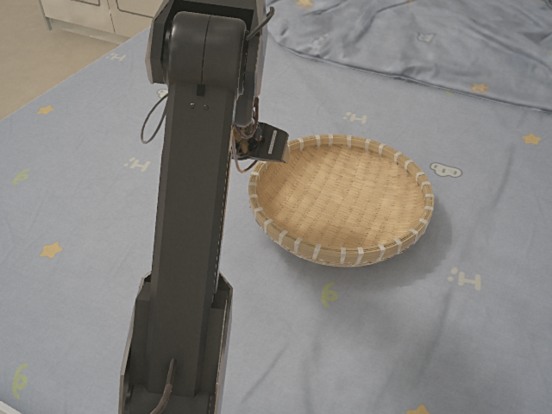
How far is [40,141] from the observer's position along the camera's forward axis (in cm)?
122.0

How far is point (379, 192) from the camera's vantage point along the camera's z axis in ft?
3.40

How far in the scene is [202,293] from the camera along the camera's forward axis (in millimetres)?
495

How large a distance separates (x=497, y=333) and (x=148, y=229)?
1.799 ft

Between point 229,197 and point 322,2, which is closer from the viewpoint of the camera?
point 229,197

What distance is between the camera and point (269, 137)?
818mm

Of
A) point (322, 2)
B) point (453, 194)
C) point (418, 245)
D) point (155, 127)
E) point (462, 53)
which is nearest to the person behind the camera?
point (418, 245)

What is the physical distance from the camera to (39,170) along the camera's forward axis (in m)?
1.15

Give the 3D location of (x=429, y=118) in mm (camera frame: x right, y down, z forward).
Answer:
(299, -173, 1216)

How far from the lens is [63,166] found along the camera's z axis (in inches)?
45.41

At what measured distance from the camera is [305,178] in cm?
105.8

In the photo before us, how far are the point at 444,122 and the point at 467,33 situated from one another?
29.5 cm

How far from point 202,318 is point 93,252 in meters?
0.53

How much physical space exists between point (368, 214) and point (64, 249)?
488 mm

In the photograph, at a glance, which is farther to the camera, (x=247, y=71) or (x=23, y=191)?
(x=23, y=191)

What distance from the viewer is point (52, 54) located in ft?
8.49

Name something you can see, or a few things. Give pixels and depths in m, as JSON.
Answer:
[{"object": "tan woven basket", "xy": [353, 197], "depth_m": 1.040}]

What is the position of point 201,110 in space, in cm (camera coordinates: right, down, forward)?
(-5.6, -7.2, 46.4)
